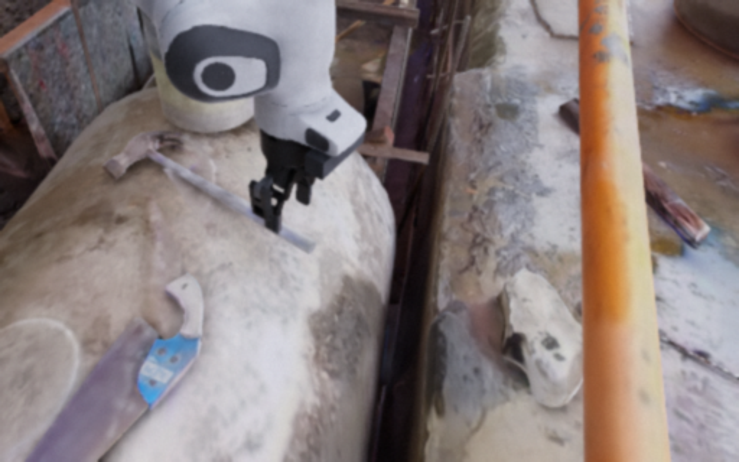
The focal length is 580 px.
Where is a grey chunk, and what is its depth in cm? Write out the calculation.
Position in the image: (541, 352)
Opposite edges: (502, 288), (578, 387)
Size in the image = sqrt((578 - 502)^2 + (387 - 288)^2) = 125 px
Real size ≈ 19.7 cm
Distance = focal length * real size / size in the image = 580 * 19.7 / 125 = 91.4 cm
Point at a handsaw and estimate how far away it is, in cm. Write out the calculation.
Position in the image: (147, 381)
Opposite edges: (99, 360), (153, 407)
Size in the image = sqrt((153 - 99)^2 + (407 - 360)^2) = 72 px
Real size ≈ 8.7 cm
Distance = focal length * real size / size in the image = 580 * 8.7 / 72 = 70.1 cm
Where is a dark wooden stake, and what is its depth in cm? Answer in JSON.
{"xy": [656, 184], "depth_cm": 120.3}
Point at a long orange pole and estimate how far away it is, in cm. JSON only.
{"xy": [634, 340], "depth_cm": 63.3}
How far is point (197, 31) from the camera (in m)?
0.535
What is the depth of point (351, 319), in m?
0.920
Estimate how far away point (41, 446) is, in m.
0.600
